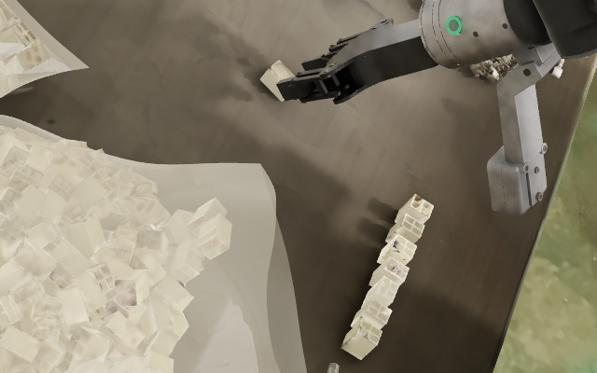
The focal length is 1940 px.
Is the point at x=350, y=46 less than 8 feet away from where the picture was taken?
Yep
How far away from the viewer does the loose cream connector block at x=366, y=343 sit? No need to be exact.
5 feet
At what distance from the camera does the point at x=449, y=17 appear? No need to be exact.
4 feet
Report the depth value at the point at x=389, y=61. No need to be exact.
5 feet
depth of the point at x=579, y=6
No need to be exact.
4 feet
